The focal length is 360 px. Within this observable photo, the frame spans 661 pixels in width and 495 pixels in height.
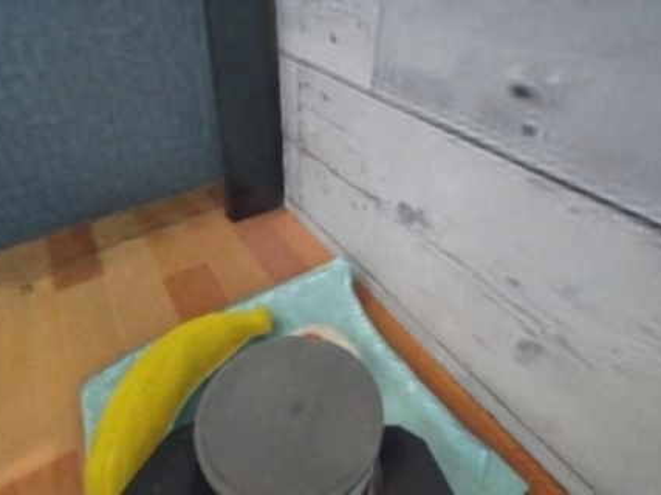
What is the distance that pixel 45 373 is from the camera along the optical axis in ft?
0.60

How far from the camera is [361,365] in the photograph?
0.09 meters

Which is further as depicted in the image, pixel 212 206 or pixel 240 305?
pixel 212 206

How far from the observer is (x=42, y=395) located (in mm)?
173

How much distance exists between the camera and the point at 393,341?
206mm

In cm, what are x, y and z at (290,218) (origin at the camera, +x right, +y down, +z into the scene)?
(-3.3, -2.3, 28.8)

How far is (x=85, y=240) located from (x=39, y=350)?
0.09 meters

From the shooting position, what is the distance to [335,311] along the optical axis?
20.2cm

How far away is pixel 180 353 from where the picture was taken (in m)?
0.15

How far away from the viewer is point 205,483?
0.09 m

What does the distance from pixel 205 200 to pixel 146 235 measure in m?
0.06

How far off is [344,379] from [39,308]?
21.6 centimetres

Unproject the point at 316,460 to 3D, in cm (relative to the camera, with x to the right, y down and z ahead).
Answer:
(-0.3, 4.3, 7.3)

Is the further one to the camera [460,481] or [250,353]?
[460,481]

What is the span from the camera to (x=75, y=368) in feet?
0.60

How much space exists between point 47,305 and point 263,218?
0.15 metres

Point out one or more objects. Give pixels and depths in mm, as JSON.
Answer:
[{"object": "yellow banana", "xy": [175, 373], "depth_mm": 148}]

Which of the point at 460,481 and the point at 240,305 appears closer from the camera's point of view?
the point at 460,481
